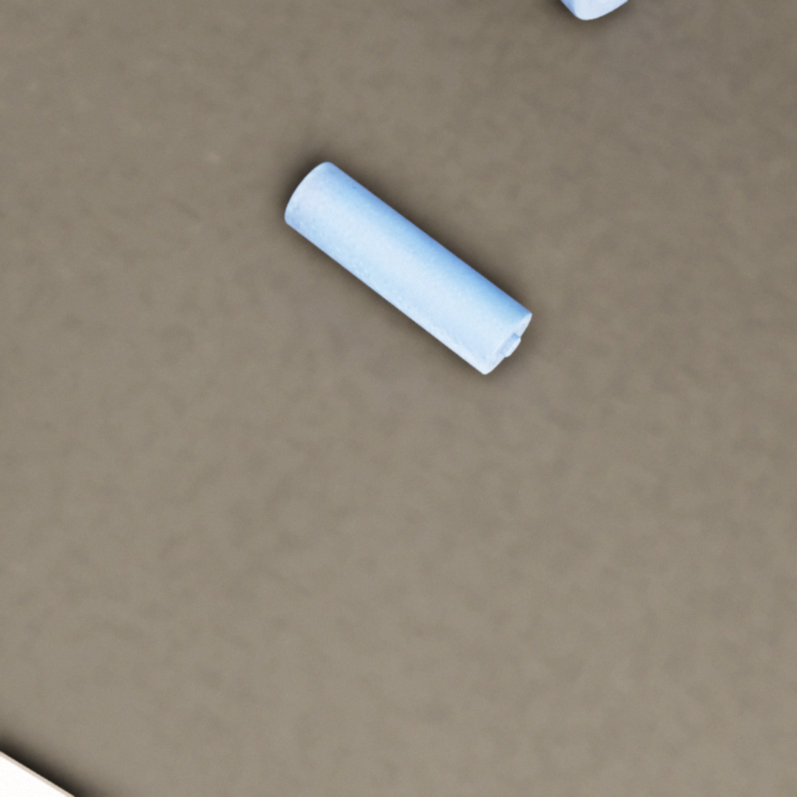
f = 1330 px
In reality, the blue cylinder @ <408, 279> is 14 millimetres wide.
The longest measurement of the blue cylinder @ <408, 279> is around 51 millimetres.
From the viewpoint of this photo, the blue cylinder @ <408, 279> is 247 millimetres away.
